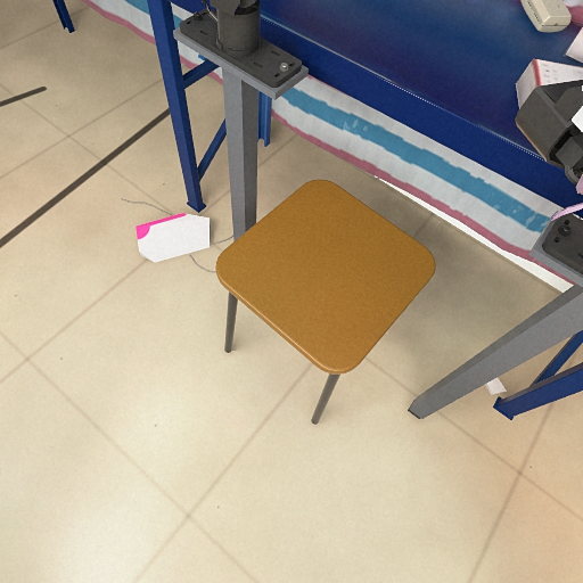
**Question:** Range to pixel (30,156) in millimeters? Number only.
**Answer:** 1452

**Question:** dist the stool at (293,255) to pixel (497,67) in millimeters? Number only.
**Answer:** 479

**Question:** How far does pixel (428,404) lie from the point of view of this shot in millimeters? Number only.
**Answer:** 1031

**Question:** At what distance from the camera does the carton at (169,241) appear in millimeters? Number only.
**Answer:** 1298

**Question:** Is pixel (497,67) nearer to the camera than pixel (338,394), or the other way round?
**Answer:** pixel (497,67)

